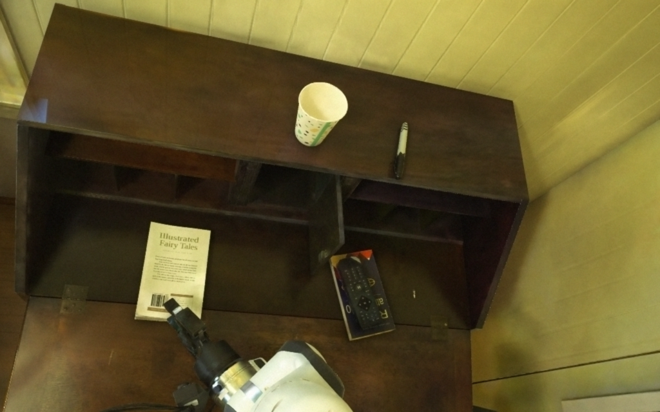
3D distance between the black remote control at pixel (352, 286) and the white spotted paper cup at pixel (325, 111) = 39 cm.
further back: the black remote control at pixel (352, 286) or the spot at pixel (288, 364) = The black remote control at pixel (352, 286).
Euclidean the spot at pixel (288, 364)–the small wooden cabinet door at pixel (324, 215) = 36 cm.
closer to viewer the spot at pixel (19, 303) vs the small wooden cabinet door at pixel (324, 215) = The small wooden cabinet door at pixel (324, 215).
